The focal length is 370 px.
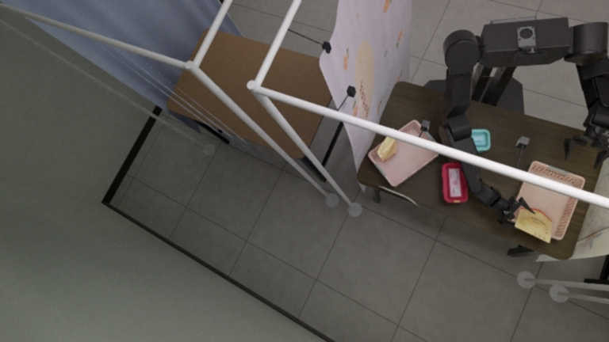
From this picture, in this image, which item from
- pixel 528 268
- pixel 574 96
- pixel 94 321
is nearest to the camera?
pixel 94 321

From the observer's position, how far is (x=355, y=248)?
2527 mm

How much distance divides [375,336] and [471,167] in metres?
1.382

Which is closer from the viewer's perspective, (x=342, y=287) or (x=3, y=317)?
(x=3, y=317)

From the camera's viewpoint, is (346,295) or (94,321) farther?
(346,295)

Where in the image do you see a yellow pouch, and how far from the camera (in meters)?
[540,226], 1.544 meters

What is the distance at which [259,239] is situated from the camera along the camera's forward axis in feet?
8.919

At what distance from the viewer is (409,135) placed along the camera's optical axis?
713 mm

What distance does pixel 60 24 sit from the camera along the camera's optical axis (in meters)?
1.049

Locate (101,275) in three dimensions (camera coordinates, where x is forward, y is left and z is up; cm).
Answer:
(167.1, 92.4, -47.6)

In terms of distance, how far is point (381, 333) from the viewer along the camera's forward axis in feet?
7.719

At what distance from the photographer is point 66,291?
1.372m

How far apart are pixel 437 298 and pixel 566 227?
1.014 meters

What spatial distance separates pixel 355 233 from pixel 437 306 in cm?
68.6

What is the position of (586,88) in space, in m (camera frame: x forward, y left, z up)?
(1.484, -1.142, 0.336)

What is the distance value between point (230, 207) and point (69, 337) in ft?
5.733

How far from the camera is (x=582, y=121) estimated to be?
7.755 feet

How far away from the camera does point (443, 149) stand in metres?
0.690
